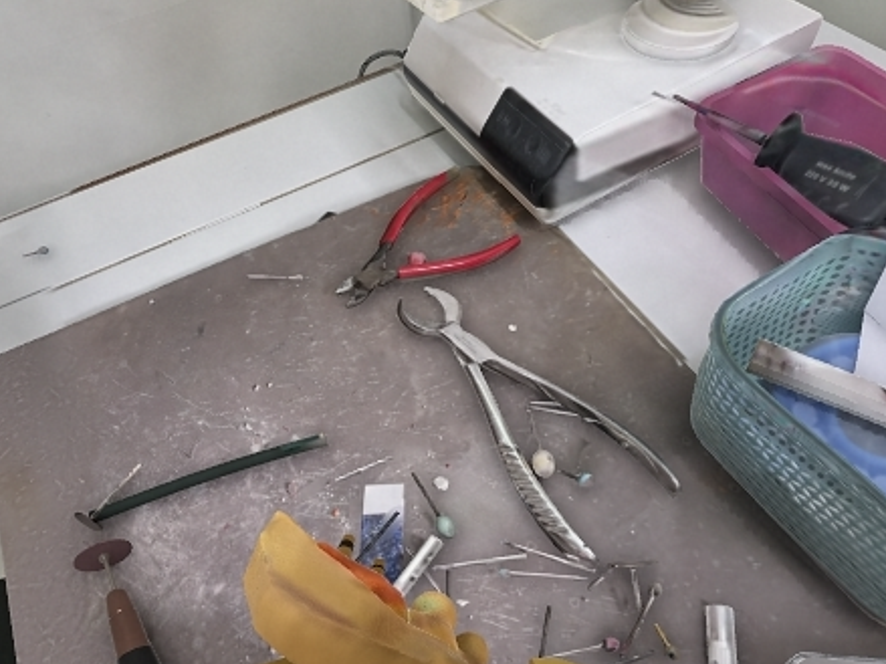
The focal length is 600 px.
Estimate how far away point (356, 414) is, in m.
0.356
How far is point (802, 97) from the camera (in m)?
0.423
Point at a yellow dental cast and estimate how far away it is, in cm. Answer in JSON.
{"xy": [340, 616], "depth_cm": 7.3}
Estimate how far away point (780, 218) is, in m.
0.361
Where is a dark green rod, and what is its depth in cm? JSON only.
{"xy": [166, 489], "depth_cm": 33.3}
